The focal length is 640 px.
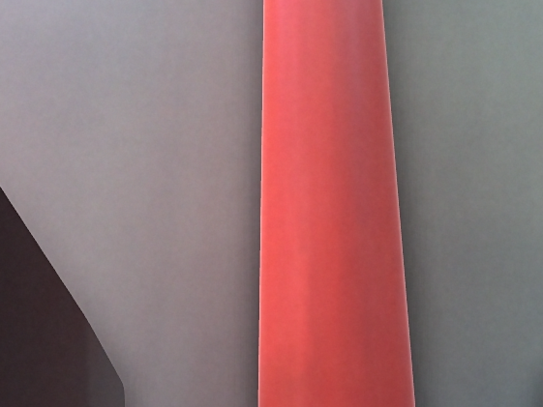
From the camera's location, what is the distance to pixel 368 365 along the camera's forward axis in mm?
77

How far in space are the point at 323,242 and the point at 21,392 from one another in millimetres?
42

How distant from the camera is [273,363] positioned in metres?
0.081

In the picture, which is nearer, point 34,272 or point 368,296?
point 34,272

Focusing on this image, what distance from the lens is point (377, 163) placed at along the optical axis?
8.9 centimetres

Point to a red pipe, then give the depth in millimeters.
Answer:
(308, 227), 84 millimeters

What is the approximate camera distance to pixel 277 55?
0.099m

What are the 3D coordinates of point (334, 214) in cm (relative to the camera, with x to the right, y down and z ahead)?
(0.8, 0.1, 8.4)

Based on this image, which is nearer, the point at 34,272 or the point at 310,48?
the point at 34,272

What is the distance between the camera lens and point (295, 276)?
8.3cm

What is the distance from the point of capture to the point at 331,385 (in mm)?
76

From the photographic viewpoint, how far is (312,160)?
8.8cm

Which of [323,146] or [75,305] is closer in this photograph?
[75,305]

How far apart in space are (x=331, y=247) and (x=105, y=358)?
3.0cm

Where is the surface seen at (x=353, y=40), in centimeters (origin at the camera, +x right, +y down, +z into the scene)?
(1.2, -2.5, 9.6)

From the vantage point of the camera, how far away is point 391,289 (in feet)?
0.273

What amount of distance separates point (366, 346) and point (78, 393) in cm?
3.3
